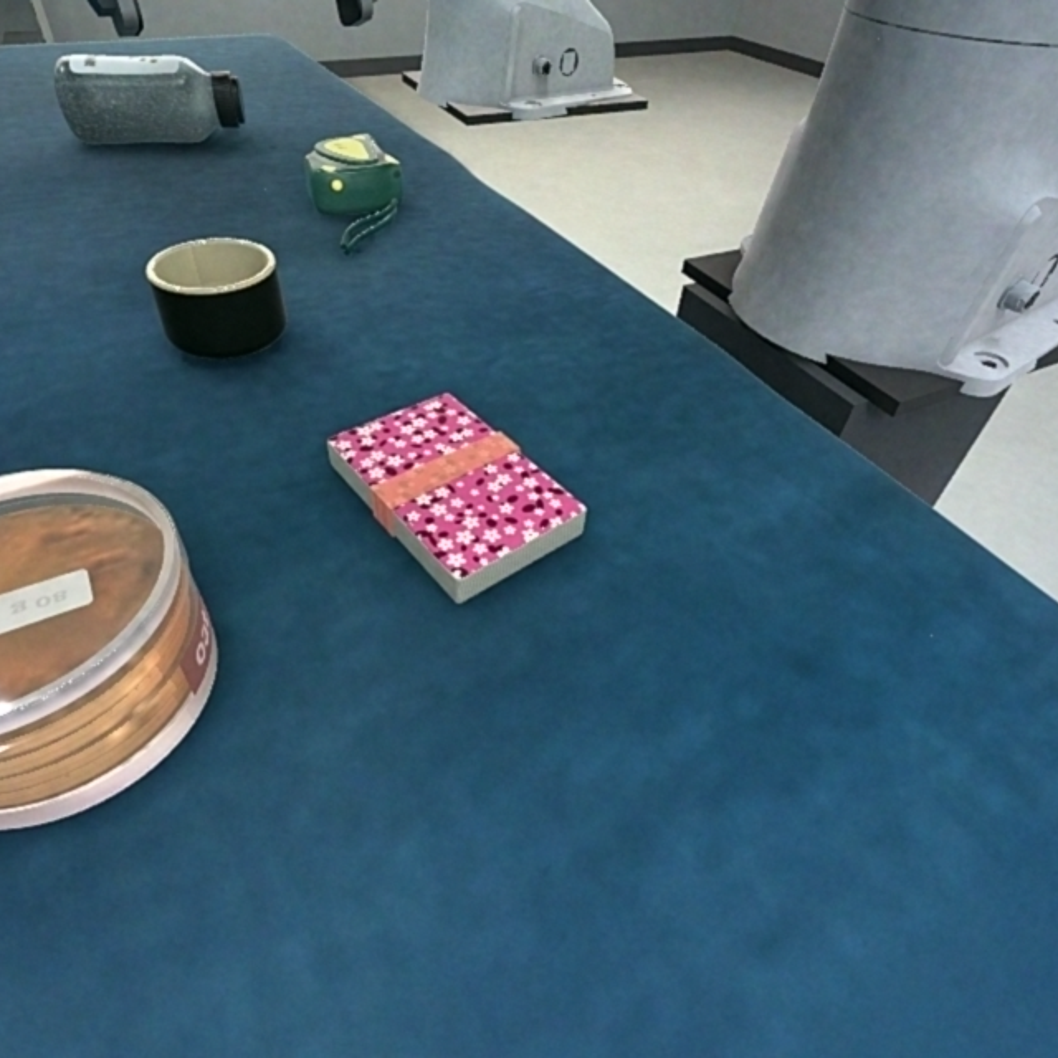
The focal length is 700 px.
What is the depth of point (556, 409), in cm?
32.8
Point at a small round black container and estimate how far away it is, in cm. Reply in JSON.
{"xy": [190, 291], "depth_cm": 31.0}
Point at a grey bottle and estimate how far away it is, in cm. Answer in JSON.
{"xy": [144, 101], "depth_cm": 53.2}
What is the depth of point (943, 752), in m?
0.210
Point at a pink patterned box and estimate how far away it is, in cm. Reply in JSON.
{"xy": [460, 501], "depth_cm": 25.8}
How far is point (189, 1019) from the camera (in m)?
0.155
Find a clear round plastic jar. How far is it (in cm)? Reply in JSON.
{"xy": [25, 691], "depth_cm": 15.5}
